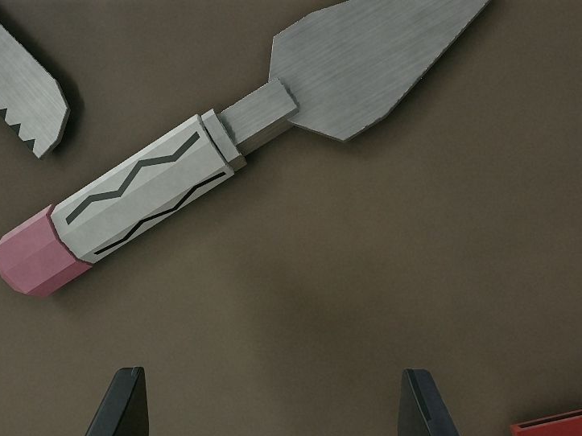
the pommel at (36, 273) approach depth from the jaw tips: 75 mm
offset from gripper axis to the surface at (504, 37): right 90 mm, up 89 mm
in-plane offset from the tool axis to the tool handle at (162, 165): left 42 mm, up 42 mm
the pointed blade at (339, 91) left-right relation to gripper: right
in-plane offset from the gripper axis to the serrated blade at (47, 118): left 101 mm, up 55 mm
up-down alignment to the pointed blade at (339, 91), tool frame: up 69 mm
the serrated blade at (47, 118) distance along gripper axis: 127 mm
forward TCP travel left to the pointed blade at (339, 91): 95 mm
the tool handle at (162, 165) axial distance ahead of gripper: 82 mm
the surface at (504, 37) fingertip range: 162 mm
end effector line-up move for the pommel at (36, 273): left 92 mm, up 1 mm
